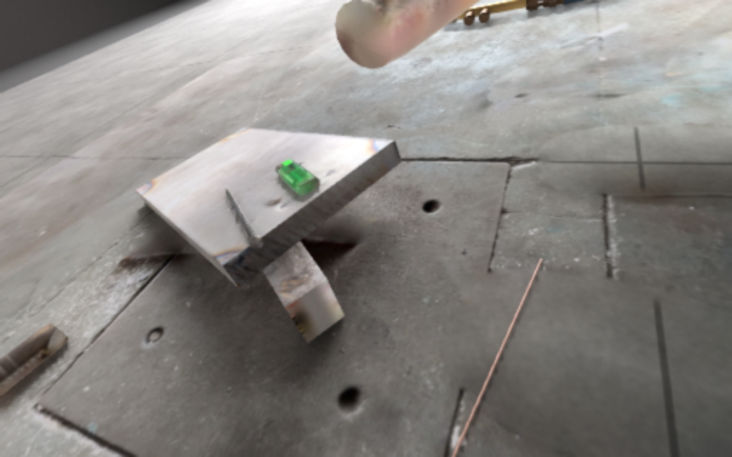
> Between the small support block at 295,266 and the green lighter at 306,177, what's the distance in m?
0.085 m.
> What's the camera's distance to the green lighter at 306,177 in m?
0.347 m.
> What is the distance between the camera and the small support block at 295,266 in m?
0.314 m.
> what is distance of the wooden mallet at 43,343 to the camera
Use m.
0.369 m.
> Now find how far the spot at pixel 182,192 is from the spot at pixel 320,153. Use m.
0.199 m.
